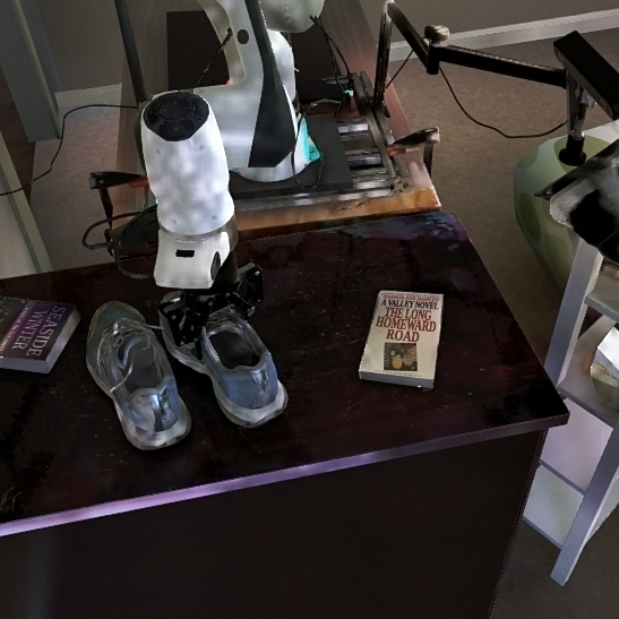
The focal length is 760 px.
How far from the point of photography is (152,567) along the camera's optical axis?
1094mm

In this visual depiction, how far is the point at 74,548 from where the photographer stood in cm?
102.0

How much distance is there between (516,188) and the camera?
7.661ft

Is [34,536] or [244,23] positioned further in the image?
[34,536]

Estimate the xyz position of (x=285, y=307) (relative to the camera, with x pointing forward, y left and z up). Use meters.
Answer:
(1.210, 0.038, 0.004)

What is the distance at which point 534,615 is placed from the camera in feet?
5.296

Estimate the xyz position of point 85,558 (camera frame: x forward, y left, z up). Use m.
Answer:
(1.043, 0.306, -0.340)

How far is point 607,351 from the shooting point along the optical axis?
1210 mm

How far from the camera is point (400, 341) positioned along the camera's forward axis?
3.687ft

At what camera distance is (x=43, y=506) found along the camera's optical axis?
965mm

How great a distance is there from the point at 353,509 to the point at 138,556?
1.014 feet

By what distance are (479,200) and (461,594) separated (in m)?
1.601

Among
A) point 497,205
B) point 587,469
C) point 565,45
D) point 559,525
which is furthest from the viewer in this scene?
point 497,205

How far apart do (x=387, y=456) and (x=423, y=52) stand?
2.298ft

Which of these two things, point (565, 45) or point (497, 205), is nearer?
point (565, 45)

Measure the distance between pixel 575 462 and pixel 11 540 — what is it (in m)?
1.007

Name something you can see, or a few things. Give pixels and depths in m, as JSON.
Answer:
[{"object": "paperback", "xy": [39, 328], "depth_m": 1.154}]

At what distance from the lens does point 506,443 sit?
1.059 meters
